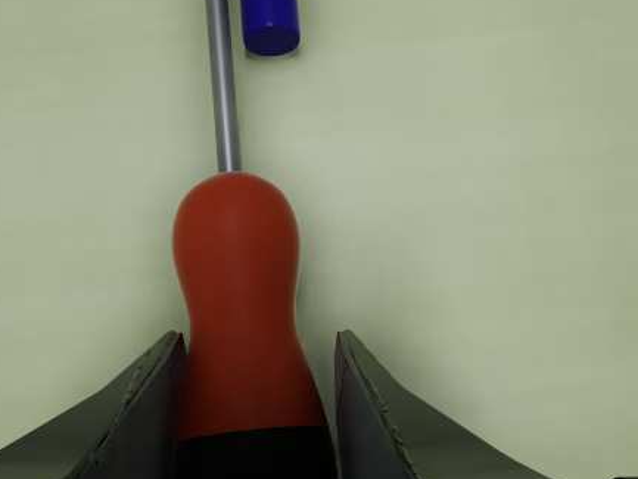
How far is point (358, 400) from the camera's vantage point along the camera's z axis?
0.112 meters

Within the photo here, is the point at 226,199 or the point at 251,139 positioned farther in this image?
the point at 251,139

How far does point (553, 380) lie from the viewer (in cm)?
15.3

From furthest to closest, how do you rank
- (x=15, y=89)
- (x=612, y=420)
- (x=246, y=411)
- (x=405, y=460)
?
(x=15, y=89), (x=612, y=420), (x=246, y=411), (x=405, y=460)

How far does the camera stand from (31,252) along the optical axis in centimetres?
16.1

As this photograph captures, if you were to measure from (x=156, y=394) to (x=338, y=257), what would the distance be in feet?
0.190

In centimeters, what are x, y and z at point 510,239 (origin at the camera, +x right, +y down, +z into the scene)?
(4.2, 0.0, 16.2)

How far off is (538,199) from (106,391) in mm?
105

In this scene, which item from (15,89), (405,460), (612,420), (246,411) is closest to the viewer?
(405,460)

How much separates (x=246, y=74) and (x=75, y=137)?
0.142ft

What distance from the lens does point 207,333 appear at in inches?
5.21

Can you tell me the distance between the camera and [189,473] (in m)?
0.122

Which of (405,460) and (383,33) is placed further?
(383,33)

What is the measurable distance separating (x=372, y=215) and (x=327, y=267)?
0.016 m

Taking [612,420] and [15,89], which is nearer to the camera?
[612,420]

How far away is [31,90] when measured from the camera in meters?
0.172

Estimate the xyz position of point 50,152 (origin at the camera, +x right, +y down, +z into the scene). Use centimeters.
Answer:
(-6.3, -2.0, 16.8)

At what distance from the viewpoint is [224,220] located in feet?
0.443

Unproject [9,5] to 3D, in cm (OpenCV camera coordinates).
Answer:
(-7.8, -5.9, 17.9)

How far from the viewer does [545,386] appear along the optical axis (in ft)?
0.501

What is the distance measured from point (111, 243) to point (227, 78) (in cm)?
4.5

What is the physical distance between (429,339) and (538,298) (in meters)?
0.026

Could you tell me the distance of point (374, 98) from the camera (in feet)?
0.564
